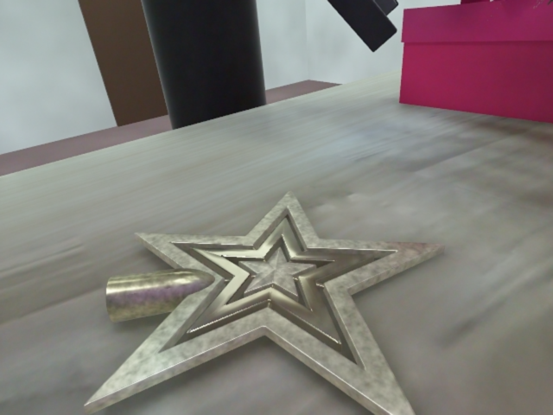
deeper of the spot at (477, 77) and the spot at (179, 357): spot at (477, 77)
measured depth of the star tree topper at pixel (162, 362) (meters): 0.113
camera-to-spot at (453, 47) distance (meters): 0.334
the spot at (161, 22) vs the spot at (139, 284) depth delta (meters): 0.314
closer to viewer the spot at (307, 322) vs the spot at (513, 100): spot at (307, 322)
